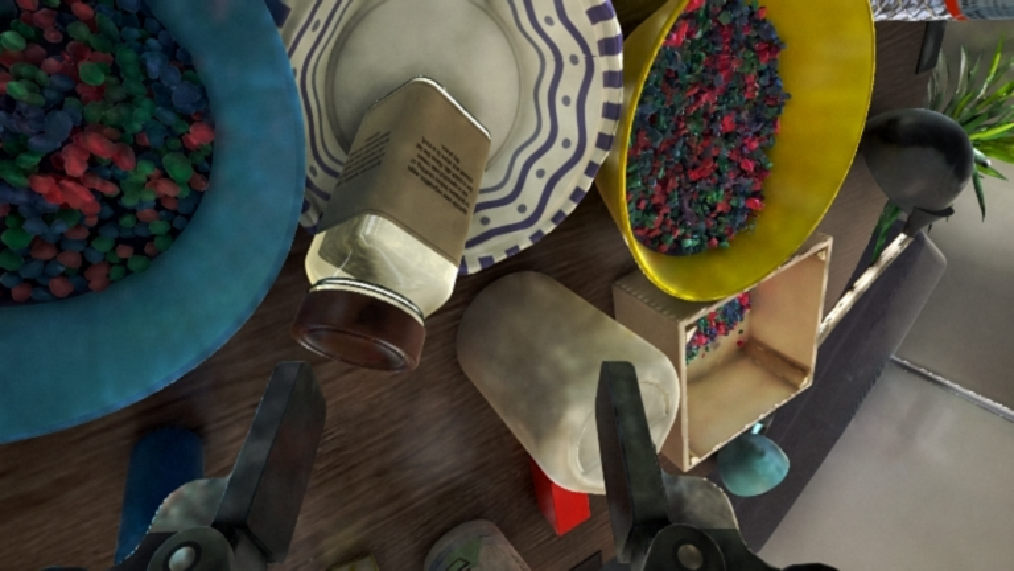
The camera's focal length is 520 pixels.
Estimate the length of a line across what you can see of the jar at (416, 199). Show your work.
Real size ≈ 5.3 cm
Endpoints: (339, 176), (472, 216)
Apparent size = √((472 − 339)² + (216 − 176)²) = 139 px
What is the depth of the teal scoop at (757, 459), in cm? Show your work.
Real size ≈ 5.9 cm
Endpoints: (724, 483), (777, 446)
Apparent size = √((777 − 724)² + (483 − 446)²) = 65 px
Depth = focal length × real size / apparent size = 520 × 5.9 / 65 = 47.2 cm
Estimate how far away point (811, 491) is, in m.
1.401
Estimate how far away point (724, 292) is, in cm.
29.7
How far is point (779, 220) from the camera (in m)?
0.320
